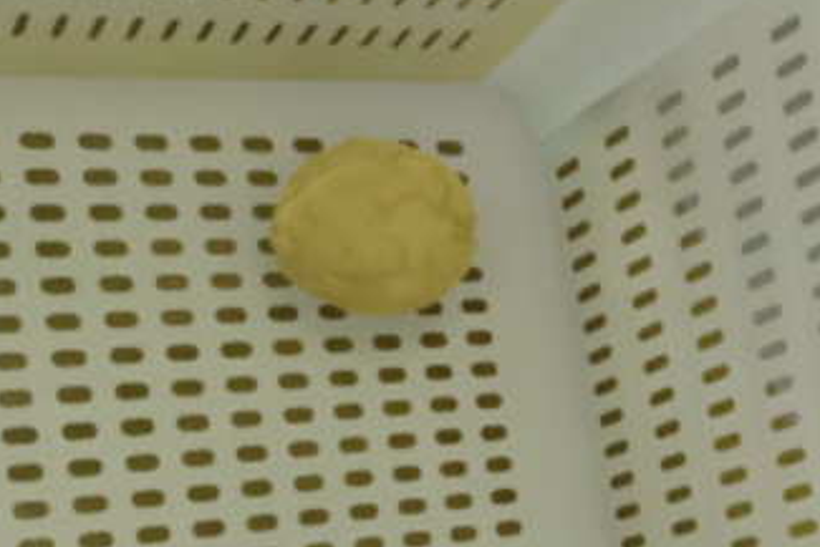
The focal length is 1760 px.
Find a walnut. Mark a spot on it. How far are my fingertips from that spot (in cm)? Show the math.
Where the fingertips would meet: at (666, 376), depth ≈ 8.1 cm
Walnut: at (344, 197), depth ≈ 36.3 cm
Ahead = object depth − fingertip depth = 36.3 − 8.1 = 28.2 cm
Right of the fingertips ≈ -5.9 cm
Down from the fingertips ≈ -5.8 cm
Straight-line distance = √(ahead² + right² + down²) = √(28.2² + (-5.9)² + (-5.8)²) = 29.4 cm
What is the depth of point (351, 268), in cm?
36.6
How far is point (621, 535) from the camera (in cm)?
42.6
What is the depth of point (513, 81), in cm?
42.4
